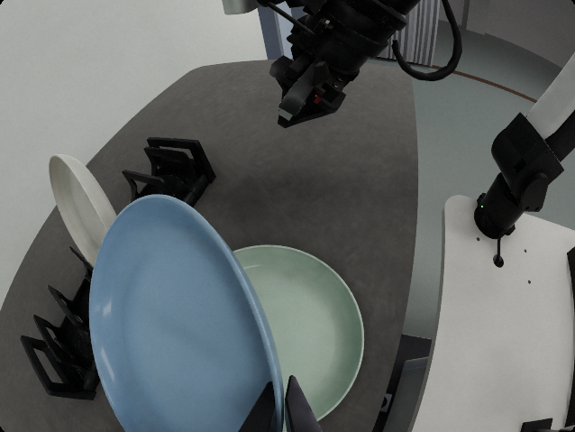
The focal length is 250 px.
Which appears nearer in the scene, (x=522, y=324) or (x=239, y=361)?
(x=239, y=361)

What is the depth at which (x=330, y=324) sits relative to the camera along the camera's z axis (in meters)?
0.230

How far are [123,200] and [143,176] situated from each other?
153mm

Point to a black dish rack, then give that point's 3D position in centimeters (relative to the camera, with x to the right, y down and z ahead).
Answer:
(66, 363), at (-25.6, 17.0, 16.4)

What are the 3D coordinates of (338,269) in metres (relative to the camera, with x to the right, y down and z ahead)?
(0.057, 0.060, 0.269)

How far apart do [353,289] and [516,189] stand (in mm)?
218

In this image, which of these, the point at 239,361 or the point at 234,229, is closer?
the point at 239,361

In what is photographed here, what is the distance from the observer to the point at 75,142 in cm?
46.5

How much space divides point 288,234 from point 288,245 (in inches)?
0.60

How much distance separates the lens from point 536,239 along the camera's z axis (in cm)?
23.4

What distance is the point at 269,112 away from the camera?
1.583 ft

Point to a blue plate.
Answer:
(196, 341)

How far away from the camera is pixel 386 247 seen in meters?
0.275

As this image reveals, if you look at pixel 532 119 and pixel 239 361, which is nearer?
pixel 239 361

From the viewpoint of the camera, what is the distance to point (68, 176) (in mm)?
236

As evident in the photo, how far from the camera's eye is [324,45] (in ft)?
0.451

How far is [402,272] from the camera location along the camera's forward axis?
25.3 cm

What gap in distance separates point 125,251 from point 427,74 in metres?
0.263

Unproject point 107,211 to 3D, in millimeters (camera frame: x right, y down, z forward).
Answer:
(-172, -4, 191)
